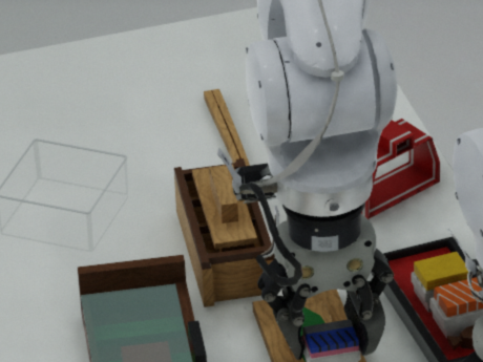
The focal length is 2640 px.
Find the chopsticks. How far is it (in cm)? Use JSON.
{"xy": [218, 109], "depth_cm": 241.5}
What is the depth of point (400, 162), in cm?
236.1
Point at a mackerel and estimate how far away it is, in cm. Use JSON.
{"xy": [334, 338], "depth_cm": 207.2}
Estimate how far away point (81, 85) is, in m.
2.467
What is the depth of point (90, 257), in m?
2.261
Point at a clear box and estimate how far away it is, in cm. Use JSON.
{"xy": [75, 207], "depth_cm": 231.5}
